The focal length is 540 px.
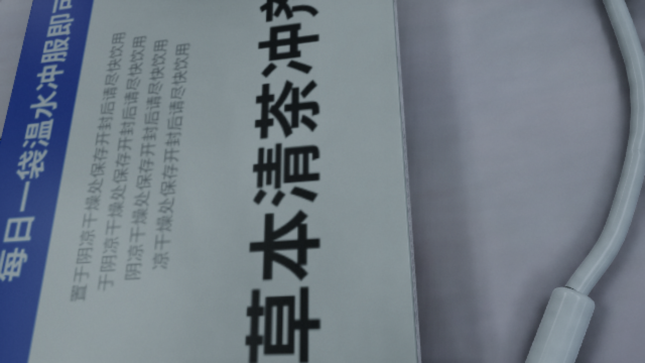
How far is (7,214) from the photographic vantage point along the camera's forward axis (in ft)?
0.407

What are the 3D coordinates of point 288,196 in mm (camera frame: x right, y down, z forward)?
(-7, 3, 111)

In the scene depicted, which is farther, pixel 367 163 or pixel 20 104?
pixel 20 104

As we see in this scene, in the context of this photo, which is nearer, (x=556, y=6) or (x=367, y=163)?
(x=367, y=163)

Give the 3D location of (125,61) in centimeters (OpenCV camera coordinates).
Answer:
(-4.9, -3.0, 13.3)

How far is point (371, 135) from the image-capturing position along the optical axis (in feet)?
0.369

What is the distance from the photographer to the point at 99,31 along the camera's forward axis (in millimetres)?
139

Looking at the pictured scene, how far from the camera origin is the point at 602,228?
0.117 metres

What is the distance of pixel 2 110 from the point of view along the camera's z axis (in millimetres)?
164

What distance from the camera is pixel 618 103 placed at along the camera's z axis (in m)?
0.126

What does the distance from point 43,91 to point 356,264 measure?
0.091 metres

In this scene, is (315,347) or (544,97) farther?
(544,97)

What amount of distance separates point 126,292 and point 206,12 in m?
0.070

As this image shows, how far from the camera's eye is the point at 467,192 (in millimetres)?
126

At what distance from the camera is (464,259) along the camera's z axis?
121 mm

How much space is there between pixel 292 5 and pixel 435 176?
2.10 inches

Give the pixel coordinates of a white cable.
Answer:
(573, 304)

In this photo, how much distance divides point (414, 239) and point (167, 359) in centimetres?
5.9
